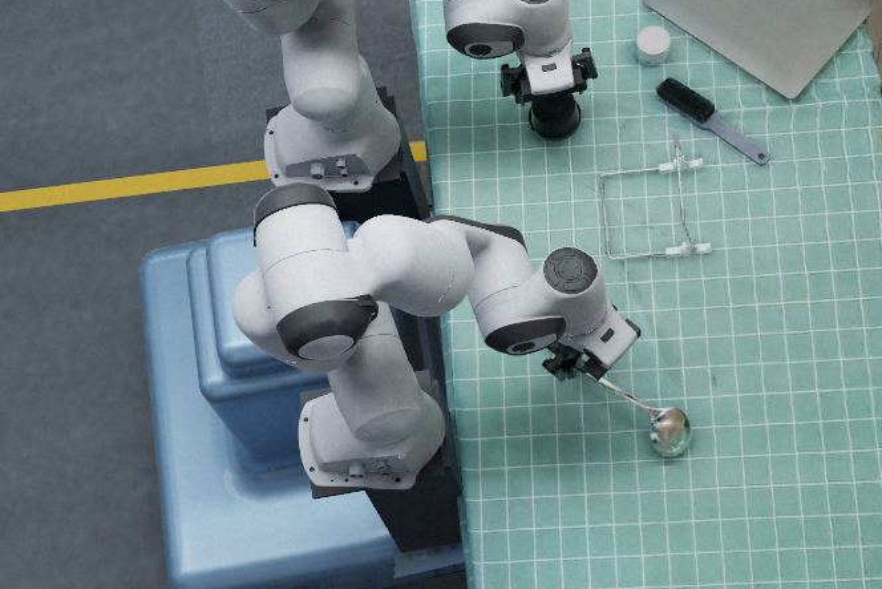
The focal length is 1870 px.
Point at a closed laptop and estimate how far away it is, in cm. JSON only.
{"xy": [769, 16], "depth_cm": 299.6}
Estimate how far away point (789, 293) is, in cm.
282.8
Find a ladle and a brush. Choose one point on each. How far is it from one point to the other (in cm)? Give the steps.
Ladle: at (676, 438), depth: about 272.5 cm
Brush: at (668, 91), depth: about 296.5 cm
Offset across the image: about 52.8 cm
Depth offset = 296.5 - 272.5 = 24.0 cm
Straight-line distance = sqrt(offset across the image^2 + depth offset^2) = sqrt(52.8^2 + 24.0^2) = 58.0 cm
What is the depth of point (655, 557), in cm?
270.7
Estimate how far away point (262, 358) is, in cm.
291.2
